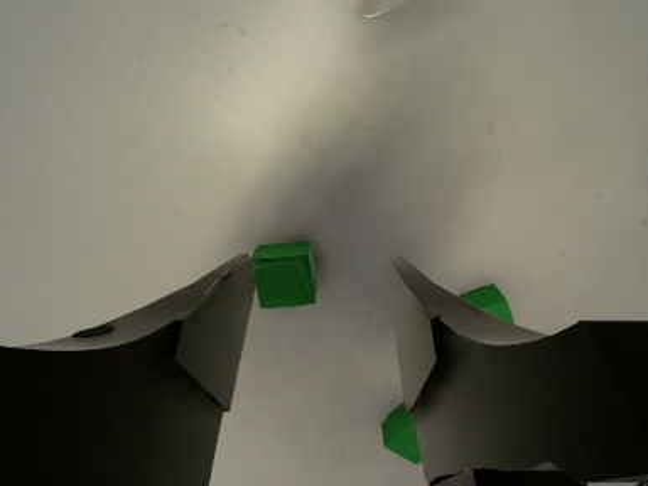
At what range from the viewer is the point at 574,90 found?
6.90 inches

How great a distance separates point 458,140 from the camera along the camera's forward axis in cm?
18.8

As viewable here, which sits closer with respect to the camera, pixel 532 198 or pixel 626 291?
pixel 532 198

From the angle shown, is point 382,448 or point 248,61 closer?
point 248,61

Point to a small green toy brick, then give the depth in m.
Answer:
[279,260], 0.198 m

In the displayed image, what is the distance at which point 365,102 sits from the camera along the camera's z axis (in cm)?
18.2

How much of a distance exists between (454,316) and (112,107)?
19.1 cm

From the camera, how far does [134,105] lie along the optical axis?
0.615 feet

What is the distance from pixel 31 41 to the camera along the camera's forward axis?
7.01 inches

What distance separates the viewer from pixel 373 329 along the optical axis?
238 millimetres

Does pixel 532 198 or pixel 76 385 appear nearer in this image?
pixel 76 385

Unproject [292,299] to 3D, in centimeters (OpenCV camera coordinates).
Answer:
(-1.6, 3.1, 20.2)

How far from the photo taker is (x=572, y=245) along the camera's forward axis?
209 mm

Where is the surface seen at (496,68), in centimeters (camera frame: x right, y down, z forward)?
(8.6, -8.6, 17.3)

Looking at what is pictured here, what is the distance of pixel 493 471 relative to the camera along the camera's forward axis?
6.7 centimetres

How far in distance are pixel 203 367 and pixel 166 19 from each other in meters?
0.160

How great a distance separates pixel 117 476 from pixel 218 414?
0.055m

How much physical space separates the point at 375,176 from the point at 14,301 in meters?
0.232
